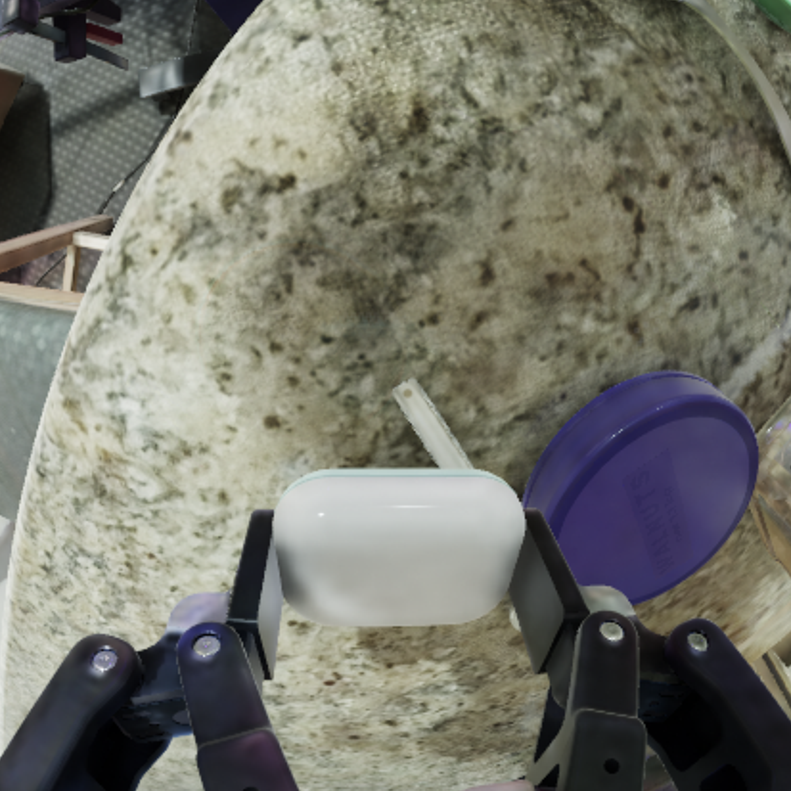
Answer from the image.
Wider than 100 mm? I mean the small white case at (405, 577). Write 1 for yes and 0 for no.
0
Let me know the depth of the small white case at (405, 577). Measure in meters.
0.102 m
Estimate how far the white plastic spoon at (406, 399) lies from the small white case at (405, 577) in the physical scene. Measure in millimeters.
71 mm
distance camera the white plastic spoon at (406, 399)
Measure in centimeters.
15.6 cm
